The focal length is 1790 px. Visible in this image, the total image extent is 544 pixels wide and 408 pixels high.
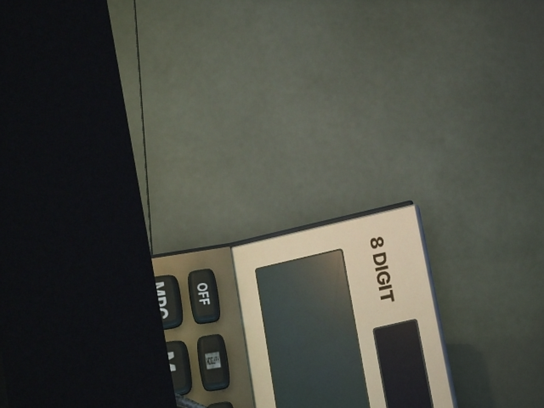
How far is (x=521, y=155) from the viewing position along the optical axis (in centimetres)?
51.7

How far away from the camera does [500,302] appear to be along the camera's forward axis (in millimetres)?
499

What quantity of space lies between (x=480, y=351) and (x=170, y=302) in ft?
0.31

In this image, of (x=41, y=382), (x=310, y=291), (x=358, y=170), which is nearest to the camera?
(x=41, y=382)

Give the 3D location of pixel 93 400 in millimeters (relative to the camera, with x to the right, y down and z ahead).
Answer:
(-18, 20, 180)

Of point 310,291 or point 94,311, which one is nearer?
point 94,311

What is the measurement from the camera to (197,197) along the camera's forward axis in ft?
1.68

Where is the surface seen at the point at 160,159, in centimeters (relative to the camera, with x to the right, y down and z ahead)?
(-3.2, -1.3, 51.7)

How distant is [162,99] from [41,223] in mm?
341

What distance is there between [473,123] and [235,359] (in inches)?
4.61

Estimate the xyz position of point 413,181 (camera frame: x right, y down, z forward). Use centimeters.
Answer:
(4.1, -0.6, 51.4)

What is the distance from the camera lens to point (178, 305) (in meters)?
0.45

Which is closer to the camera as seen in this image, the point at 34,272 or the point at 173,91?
the point at 34,272

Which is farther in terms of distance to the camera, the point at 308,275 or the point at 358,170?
the point at 358,170

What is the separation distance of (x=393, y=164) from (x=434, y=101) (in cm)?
2.4

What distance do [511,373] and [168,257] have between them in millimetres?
102

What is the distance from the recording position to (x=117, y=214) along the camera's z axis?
19.6 centimetres

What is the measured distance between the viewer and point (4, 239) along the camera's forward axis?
0.588 feet

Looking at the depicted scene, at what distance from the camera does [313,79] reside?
1.729ft

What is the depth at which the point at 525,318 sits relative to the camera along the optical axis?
0.50 metres

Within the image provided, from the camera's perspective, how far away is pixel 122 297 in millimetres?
191

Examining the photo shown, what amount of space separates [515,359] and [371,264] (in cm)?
6.6

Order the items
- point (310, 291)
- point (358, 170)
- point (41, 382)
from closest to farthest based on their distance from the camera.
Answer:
point (41, 382)
point (310, 291)
point (358, 170)
